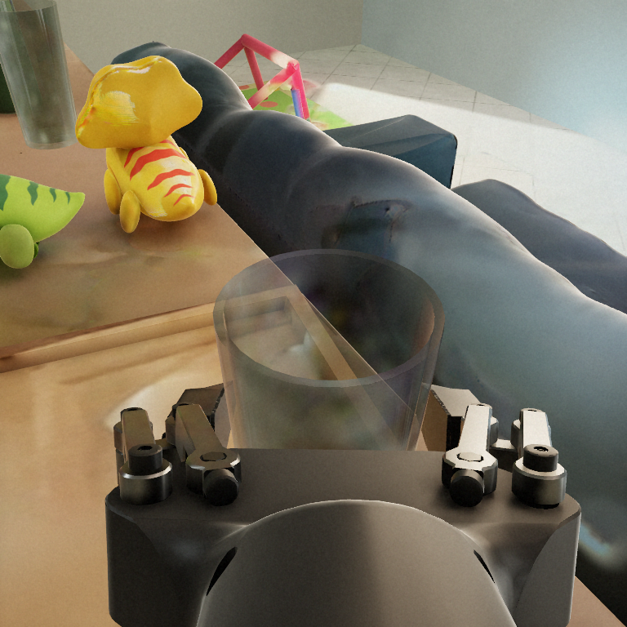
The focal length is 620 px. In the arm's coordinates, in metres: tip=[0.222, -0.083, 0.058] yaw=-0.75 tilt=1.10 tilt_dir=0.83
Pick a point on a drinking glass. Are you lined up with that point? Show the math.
Drinking glass: pixel (332, 371)
Where the gripper would land if it went straight down: (320, 514)
Gap right in the picture: about 0.003 m
Gap up in the picture: about 0.008 m
Picture right, in the arm's axes = (cos(yaw), sin(yaw)) = (cos(-0.75), sin(-0.75)) = (0.732, -0.682)
Picture up, in the arm's axes = (-sin(yaw), cos(yaw)) = (0.682, 0.732)
Move = gap right * picture right + gap up * picture up = 0.003 * (0.732, -0.682) + 0.008 * (0.682, 0.732) = (0.008, 0.004) m
Goal = tip + move = (0.222, -0.083) + (0.008, 0.004) = (0.230, -0.079) m
Length of the move = sqrt(0.008^2 + 0.004^2) = 0.009 m
Lined up (within 0.02 m)? 0.009 < 0.02, so yes
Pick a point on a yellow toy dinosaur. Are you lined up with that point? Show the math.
Yellow toy dinosaur: pixel (113, 122)
Where the gripper would land if it went straight down: (320, 514)
Gap right in the picture: about -0.162 m
Gap up in the picture: about 0.313 m
Picture right, in the arm's axes = (cos(yaw), sin(yaw)) = (cos(-0.75), sin(-0.75)) = (0.732, -0.682)
Picture up, in the arm's axes = (-sin(yaw), cos(yaw)) = (0.682, 0.732)
Move = gap right * picture right + gap up * picture up = -0.162 * (0.732, -0.682) + 0.313 * (0.682, 0.732) = (0.095, 0.340) m
Goal = tip + move = (0.222, -0.083) + (0.095, 0.340) = (0.317, 0.257) m
Length of the move = sqrt(0.095^2 + 0.340^2) = 0.353 m
Lined up (within 0.02 m)? 0.353 >= 0.02, so no
